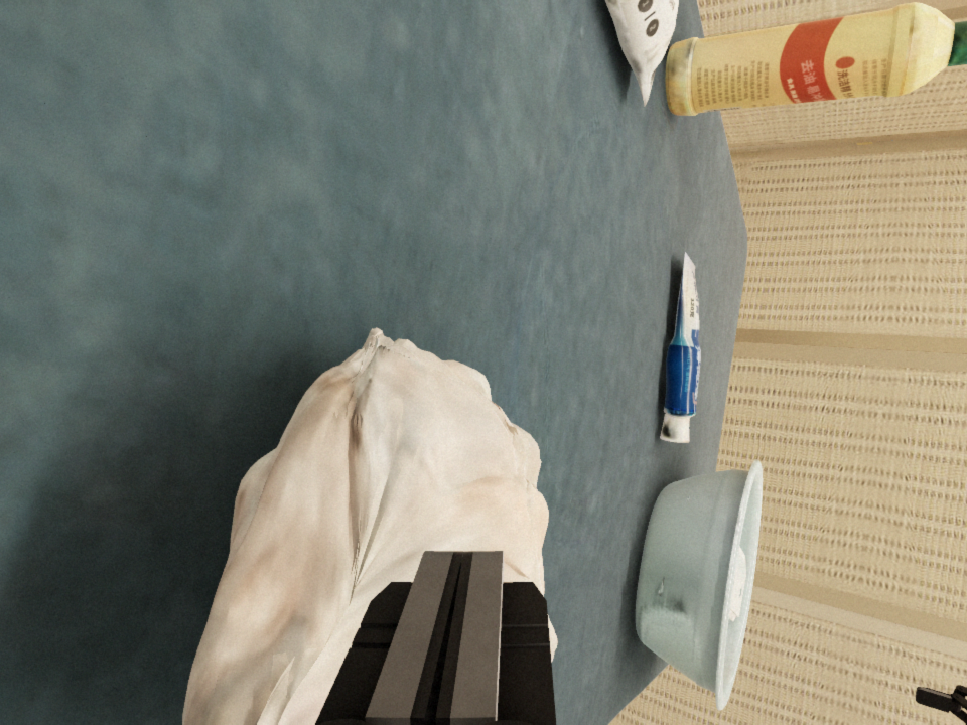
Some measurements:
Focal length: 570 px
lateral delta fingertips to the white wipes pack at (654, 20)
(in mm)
91 mm to the right

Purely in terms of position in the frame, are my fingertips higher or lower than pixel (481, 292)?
lower

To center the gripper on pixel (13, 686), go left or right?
left

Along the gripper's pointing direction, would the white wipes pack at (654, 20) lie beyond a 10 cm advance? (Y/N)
Y

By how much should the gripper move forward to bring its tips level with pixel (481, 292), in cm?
~19.5 cm

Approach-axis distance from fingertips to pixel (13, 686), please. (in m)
~0.024 m

